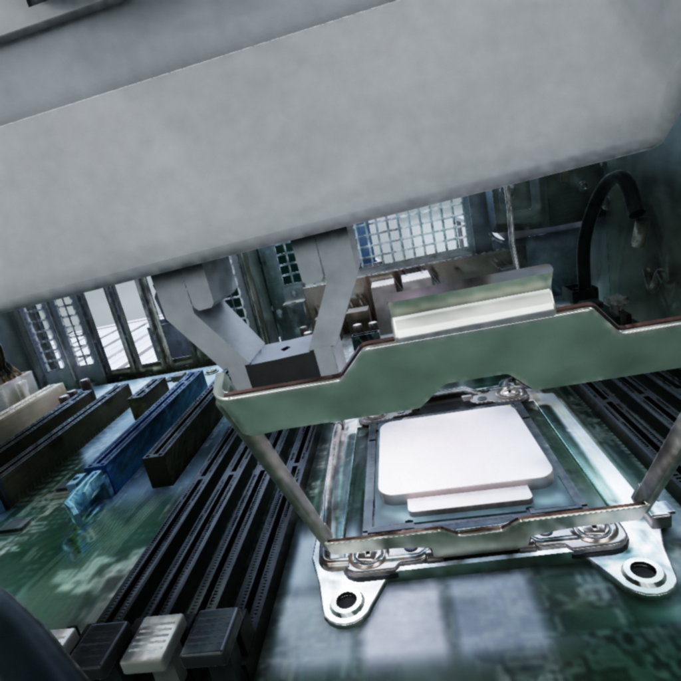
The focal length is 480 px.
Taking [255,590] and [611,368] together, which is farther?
[255,590]

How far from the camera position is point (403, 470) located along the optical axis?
0.423ft

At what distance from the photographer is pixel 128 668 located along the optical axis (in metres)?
0.078

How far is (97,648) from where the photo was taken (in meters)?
0.081

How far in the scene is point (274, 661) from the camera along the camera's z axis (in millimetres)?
89

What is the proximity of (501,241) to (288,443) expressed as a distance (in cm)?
18.0

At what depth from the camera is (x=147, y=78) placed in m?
0.103

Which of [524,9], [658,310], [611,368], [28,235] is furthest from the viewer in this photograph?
[658,310]

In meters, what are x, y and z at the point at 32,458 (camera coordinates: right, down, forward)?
(-0.116, 0.045, 0.183)

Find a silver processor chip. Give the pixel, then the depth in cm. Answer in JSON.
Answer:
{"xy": [458, 477], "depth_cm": 12.1}

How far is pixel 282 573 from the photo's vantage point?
11.1 cm

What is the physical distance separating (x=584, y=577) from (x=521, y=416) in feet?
0.205

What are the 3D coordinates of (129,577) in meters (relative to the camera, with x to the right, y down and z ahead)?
(-0.049, 0.055, 0.113)

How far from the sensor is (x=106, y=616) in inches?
4.04

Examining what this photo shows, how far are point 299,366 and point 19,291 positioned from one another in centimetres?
7.0

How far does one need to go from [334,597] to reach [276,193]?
0.085m

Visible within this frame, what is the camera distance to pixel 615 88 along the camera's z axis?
0.309 feet

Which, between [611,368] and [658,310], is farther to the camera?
[658,310]
